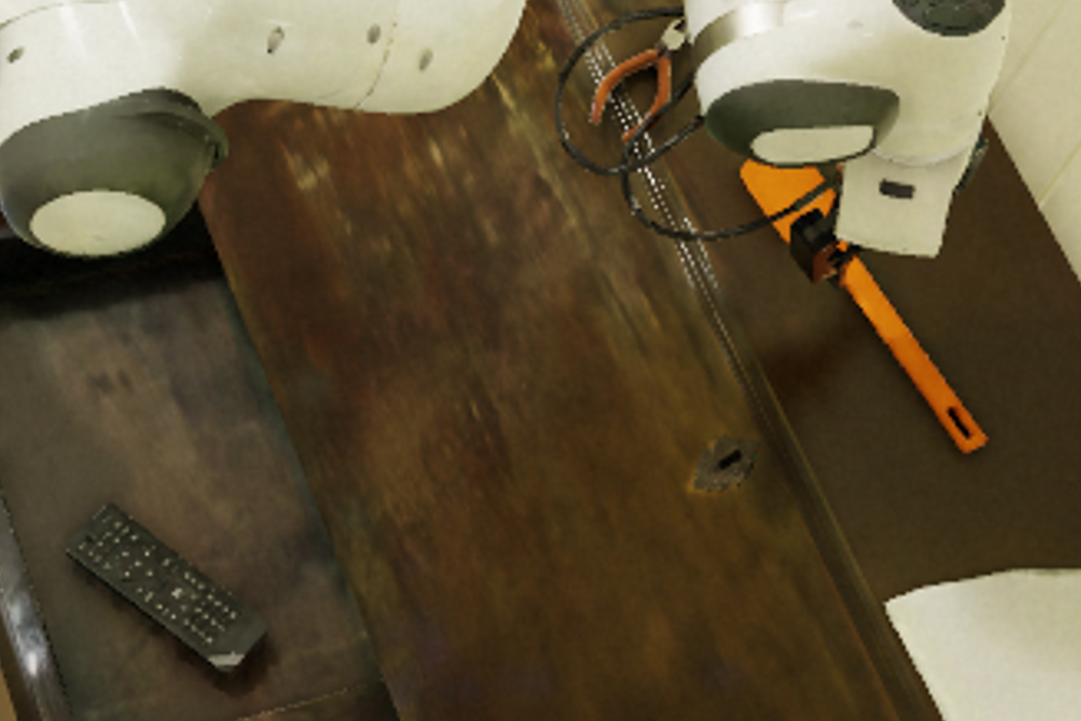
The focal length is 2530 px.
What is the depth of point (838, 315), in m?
1.76
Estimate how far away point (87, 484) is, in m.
1.96
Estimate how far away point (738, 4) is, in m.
1.44
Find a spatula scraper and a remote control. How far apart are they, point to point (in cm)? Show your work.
Spatula scraper: pixel (887, 322), depth ≈ 175.3 cm
Remote control: pixel (143, 573), depth ≈ 190.5 cm
Offset in the image plane ≈ 57.3 cm
Depth offset = 190.5 - 175.3 = 15.2 cm
Total distance = sqrt(offset in the image plane^2 + depth offset^2) = sqrt(57.3^2 + 15.2^2) = 59.3 cm
